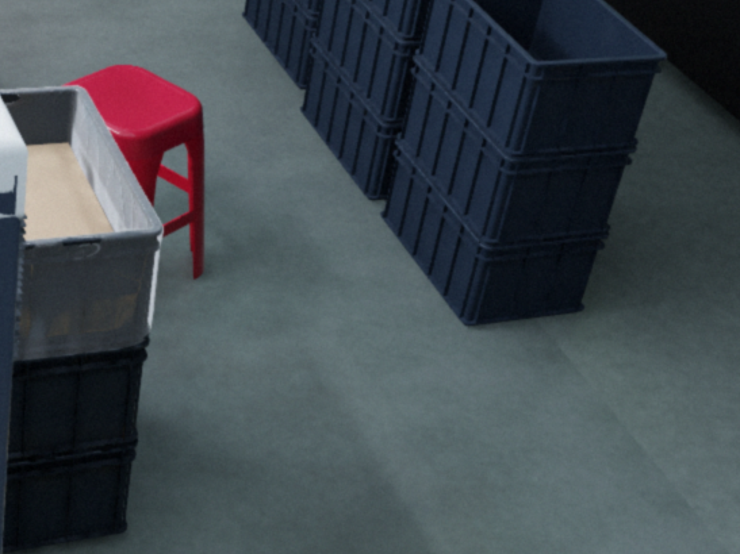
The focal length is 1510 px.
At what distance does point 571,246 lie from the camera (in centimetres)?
386.5

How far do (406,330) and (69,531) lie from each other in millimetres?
1146

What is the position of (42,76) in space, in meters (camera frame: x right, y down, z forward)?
(-1.000, -0.615, 4.579)

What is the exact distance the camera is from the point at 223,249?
3975mm

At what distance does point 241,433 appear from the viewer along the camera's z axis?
337.9cm

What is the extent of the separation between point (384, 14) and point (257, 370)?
1.107 meters

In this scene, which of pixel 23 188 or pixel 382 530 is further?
pixel 382 530

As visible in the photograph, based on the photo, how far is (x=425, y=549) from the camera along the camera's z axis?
3180mm

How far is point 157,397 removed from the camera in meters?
3.426

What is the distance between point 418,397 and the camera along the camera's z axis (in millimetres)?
3601

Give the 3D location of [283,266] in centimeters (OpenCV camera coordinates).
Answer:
(-22.7, -2.7, 395.6)

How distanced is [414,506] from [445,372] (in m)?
0.503

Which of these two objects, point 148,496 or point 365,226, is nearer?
point 148,496

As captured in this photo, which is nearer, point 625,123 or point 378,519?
point 378,519

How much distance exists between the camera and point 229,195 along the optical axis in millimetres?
4201

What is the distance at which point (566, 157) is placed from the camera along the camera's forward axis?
3.656 meters

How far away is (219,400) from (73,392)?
28.10 inches
